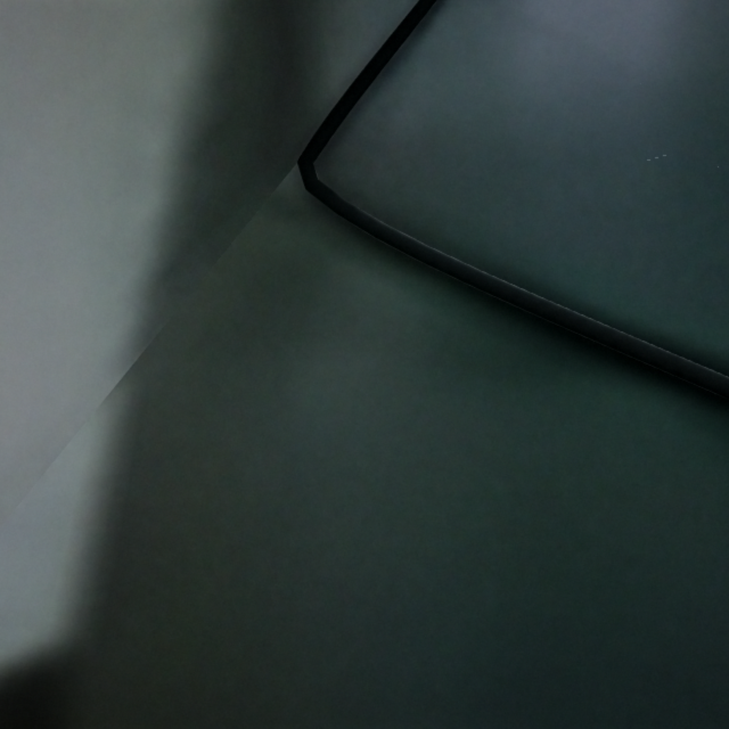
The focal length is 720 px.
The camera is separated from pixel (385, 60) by 34.5 centimeters.
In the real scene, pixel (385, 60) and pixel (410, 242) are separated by 10.6 centimeters, point to point.
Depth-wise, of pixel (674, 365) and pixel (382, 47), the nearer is pixel (674, 365).
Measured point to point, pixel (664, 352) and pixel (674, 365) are 0.6 centimeters apart.
